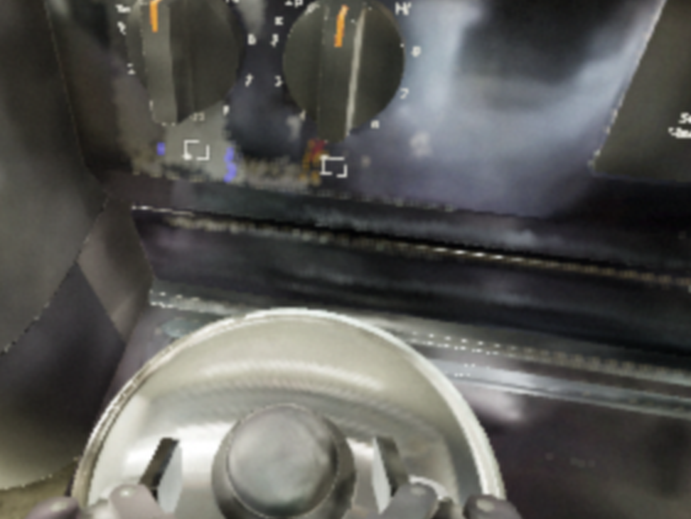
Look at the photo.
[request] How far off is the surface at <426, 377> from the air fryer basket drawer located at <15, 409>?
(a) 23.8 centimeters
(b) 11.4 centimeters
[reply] (a)
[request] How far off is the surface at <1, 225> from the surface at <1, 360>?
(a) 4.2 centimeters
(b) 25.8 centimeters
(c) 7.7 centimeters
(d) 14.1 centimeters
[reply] (c)
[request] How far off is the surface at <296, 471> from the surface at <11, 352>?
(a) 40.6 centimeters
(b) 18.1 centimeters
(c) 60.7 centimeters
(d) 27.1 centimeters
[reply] (b)
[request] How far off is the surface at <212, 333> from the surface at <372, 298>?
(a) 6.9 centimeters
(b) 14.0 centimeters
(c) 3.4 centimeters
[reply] (b)
